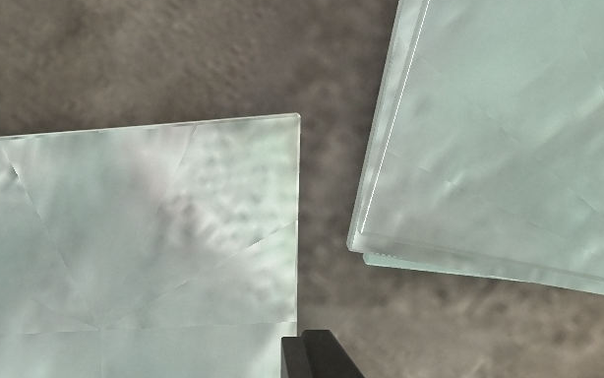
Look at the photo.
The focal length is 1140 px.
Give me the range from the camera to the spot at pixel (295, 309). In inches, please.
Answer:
About 7.3 in from the camera.
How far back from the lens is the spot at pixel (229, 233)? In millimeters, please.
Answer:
That's 182 mm.
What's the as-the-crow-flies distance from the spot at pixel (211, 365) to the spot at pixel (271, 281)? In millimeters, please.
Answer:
~17 mm
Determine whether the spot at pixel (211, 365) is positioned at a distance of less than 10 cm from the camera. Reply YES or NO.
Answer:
NO
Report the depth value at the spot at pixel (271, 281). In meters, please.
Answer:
Somewhere near 0.184 m.
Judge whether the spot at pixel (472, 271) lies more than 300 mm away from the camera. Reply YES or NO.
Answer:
NO
